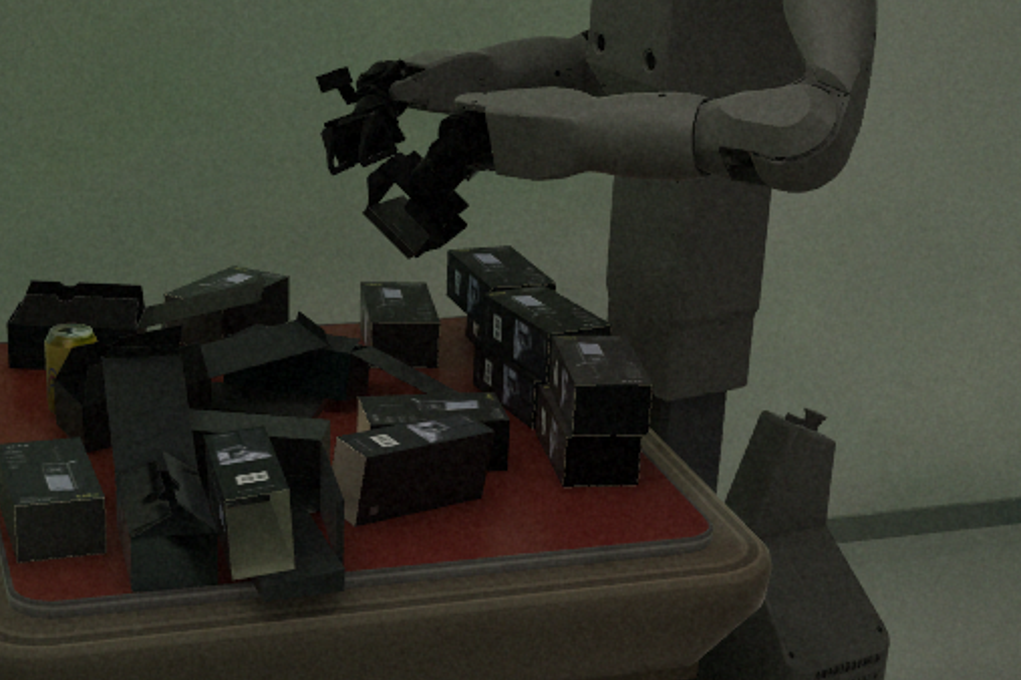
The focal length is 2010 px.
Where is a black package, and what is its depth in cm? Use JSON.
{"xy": [389, 310], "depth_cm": 288.6}
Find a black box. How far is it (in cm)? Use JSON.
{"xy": [313, 572], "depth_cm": 220.8}
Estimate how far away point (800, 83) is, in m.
2.36
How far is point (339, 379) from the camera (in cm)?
268.1
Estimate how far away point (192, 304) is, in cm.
280.3
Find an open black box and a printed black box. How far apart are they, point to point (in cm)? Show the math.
Open black box: pixel (162, 449), depth ≈ 234.5 cm
Printed black box: pixel (371, 481), depth ≈ 234.9 cm
Difference across the image ≈ 24.7 cm
Depth difference = 234.9 - 234.5 = 0.4 cm
Total distance = sqrt(difference across the image^2 + depth difference^2) = sqrt(24.7^2 + 0.4^2) = 24.7 cm
